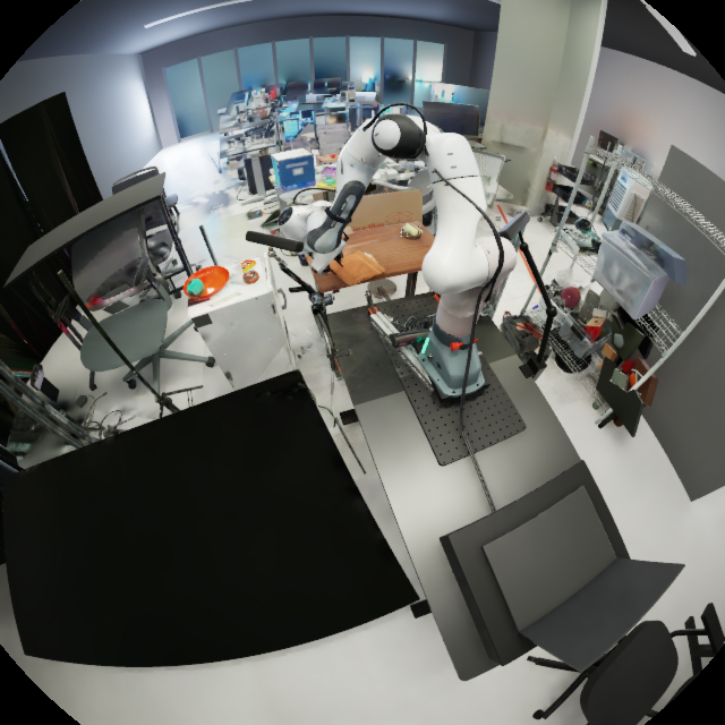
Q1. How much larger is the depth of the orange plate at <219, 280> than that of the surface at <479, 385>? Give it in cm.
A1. Around 20.8 centimetres.

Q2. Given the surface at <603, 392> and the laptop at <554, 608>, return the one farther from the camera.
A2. The surface at <603, 392>.

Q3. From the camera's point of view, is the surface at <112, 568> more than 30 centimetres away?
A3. Yep.

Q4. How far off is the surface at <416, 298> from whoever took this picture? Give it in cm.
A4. Around 118.1 centimetres.

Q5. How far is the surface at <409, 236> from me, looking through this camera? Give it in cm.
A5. Around 132.9 centimetres.

